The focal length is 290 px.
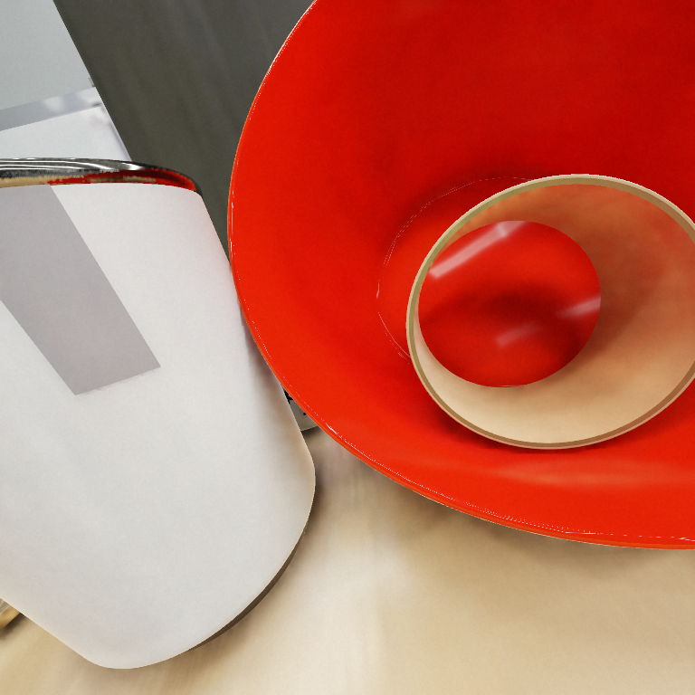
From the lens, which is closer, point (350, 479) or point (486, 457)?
point (486, 457)

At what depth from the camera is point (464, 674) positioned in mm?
53

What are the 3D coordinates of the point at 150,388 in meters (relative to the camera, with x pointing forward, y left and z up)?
(0.048, 0.032, -0.007)

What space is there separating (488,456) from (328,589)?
0.169 ft

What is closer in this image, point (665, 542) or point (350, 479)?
point (665, 542)

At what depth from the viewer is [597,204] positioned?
69 millimetres

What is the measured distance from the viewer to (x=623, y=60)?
87mm

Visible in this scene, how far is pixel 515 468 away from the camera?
0.219ft

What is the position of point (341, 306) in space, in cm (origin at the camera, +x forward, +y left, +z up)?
(11.8, 0.2, 1.7)

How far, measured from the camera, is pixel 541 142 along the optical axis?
4.50 inches

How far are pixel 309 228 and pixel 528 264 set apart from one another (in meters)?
0.089

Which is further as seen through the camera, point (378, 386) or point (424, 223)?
point (424, 223)

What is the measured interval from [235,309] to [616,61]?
0.134 m

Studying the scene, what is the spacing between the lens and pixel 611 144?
10.2 centimetres

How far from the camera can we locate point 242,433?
63 millimetres

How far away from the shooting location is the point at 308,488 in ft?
0.277

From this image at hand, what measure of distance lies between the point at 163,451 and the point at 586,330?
13.7cm

